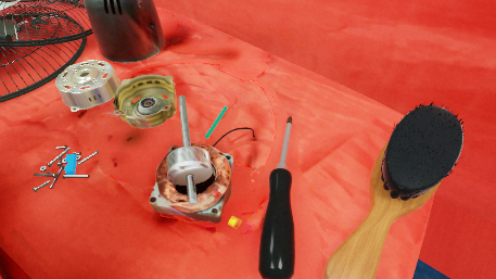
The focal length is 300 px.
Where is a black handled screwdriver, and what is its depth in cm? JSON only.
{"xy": [275, 252], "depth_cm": 25.1}
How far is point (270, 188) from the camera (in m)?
0.30
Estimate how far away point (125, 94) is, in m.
0.42
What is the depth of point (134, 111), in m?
0.41
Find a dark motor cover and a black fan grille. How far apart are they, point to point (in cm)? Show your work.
Dark motor cover: at (121, 25), depth: about 44.2 cm
Black fan grille: at (50, 77), depth: about 45.2 cm
Gap in the image plane: about 13.5 cm
Depth gap = 45.2 - 44.2 = 1.0 cm
Straight-line distance = sqrt(gap in the image plane^2 + depth gap^2) = sqrt(13.5^2 + 1.0^2) = 13.5 cm
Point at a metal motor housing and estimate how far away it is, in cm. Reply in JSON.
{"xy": [104, 89], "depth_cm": 41.3}
